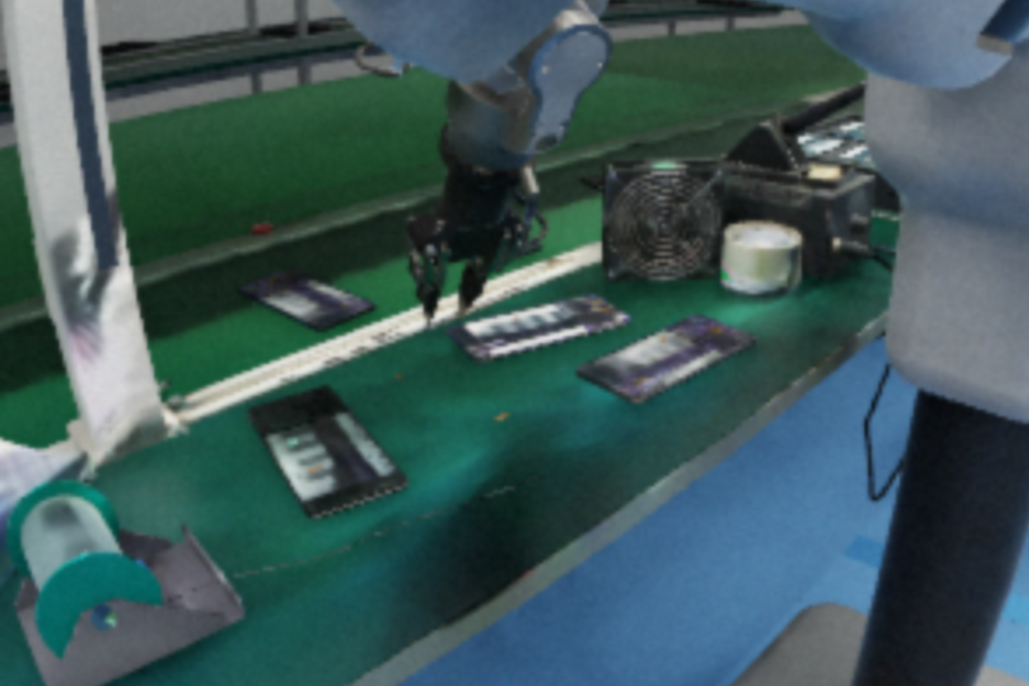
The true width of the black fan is 5.2 inches.
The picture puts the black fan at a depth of 34.6 inches.
